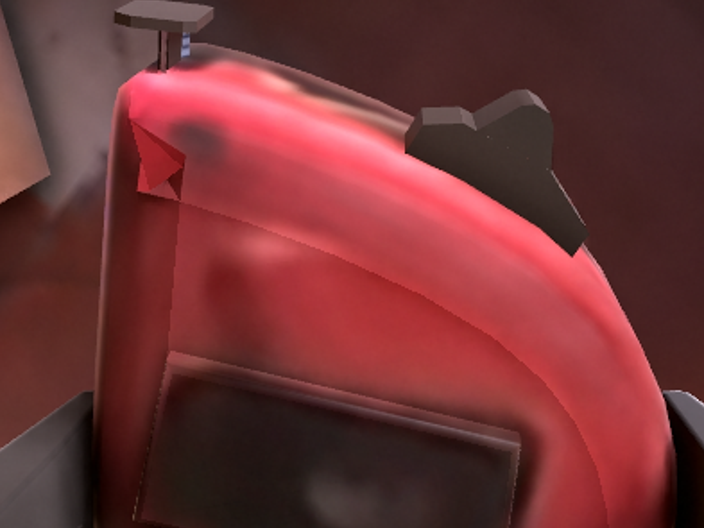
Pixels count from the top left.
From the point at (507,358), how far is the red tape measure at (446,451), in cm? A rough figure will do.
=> 1cm
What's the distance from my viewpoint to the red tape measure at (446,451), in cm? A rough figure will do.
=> 9cm
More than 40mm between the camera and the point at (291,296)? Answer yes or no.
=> yes
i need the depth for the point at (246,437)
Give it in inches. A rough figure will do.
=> 4in
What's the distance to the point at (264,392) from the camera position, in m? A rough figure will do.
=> 0.09m
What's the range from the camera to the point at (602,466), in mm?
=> 97mm
